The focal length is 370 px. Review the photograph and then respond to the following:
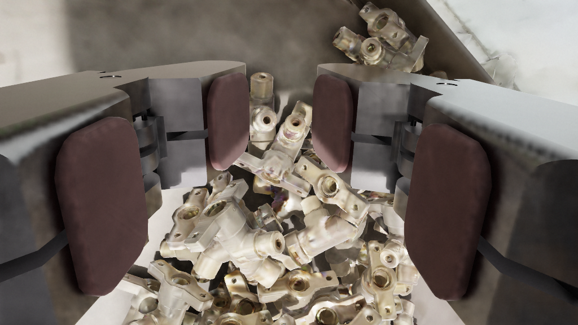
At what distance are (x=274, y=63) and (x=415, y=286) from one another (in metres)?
0.171

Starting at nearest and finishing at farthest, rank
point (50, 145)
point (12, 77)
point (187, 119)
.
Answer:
point (50, 145), point (187, 119), point (12, 77)

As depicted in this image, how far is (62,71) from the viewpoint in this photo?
151 millimetres

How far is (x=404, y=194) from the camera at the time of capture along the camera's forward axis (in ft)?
0.322

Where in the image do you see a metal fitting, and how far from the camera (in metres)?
(279,174), 0.158 metres

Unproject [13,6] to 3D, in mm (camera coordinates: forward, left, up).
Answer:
(141, 106, 60)

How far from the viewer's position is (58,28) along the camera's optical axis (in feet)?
0.484

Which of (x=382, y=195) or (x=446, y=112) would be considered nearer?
(x=446, y=112)

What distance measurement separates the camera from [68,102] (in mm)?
63

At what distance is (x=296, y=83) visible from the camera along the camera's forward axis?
0.616 feet

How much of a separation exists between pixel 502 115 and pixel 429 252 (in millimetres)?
27

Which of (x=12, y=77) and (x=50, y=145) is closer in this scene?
(x=50, y=145)

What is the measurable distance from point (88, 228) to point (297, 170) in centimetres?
11.1

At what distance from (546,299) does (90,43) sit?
17.0cm

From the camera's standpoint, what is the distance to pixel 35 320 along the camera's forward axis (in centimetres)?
5.3

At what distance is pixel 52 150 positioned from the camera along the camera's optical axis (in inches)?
2.08

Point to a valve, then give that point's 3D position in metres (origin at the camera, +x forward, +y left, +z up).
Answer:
[227, 220], at (0.136, 0.023, -0.022)

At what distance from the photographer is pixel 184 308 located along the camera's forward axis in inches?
6.33

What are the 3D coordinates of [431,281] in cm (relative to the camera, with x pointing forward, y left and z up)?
(6.8, -2.6, -2.2)
